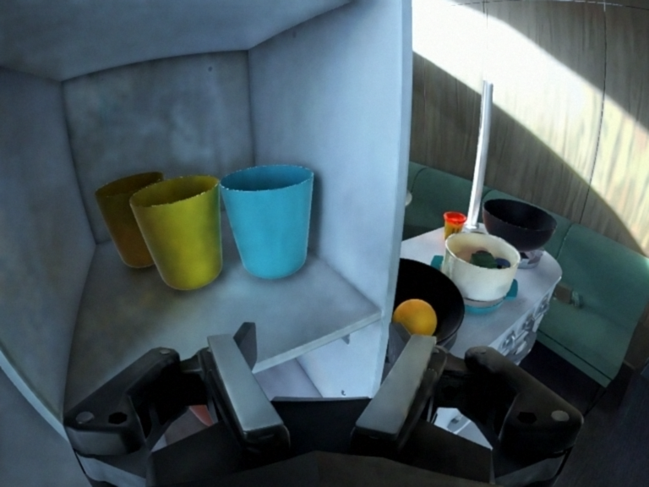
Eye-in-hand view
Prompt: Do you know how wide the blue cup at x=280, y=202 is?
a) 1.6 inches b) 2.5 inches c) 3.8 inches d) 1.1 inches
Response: b)

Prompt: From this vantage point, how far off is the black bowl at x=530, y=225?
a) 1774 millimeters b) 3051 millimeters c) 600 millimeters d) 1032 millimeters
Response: c)

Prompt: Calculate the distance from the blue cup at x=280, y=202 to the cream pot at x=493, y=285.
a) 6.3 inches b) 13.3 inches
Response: b)

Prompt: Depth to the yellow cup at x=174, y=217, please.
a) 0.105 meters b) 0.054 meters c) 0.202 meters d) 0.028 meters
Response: c)

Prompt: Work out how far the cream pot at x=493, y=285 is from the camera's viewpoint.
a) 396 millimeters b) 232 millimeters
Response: a)

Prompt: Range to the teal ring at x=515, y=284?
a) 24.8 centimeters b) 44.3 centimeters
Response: b)

